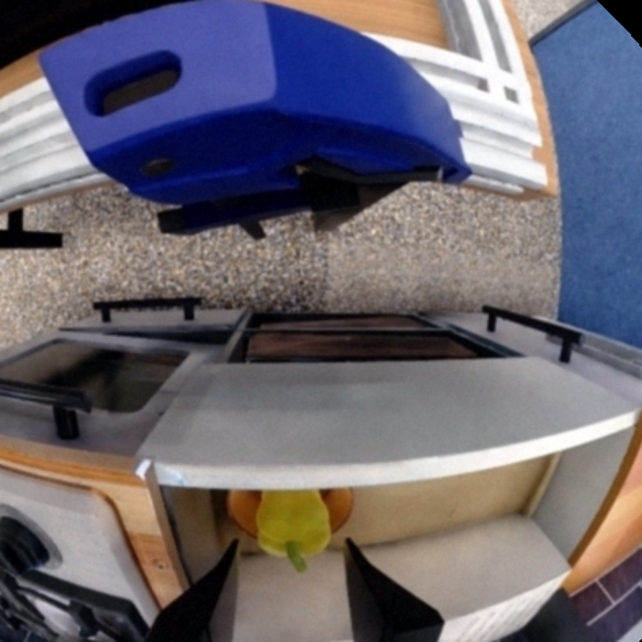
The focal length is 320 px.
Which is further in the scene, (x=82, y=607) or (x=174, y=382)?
(x=174, y=382)

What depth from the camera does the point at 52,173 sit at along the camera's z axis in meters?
0.062

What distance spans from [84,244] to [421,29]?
71.9 centimetres

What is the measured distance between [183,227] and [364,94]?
104 millimetres

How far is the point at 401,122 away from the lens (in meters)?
0.047

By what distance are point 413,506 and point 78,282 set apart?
0.737m

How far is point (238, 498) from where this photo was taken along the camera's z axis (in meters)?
0.189

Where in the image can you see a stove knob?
(10, 539)

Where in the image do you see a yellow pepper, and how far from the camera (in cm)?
(288, 527), 14.7 cm

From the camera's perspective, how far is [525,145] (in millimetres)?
82

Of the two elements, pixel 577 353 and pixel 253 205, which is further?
pixel 577 353

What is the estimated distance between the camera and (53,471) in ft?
0.317

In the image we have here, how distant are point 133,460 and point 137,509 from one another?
2.3cm

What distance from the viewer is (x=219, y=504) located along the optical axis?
208mm

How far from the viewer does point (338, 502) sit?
0.655 feet

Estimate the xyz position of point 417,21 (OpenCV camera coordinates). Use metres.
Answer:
(0.042, -0.118, 0.084)

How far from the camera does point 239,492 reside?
0.193m

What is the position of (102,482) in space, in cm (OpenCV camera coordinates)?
(-9.1, 6.8, 10.0)

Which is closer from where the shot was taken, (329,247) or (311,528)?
(311,528)
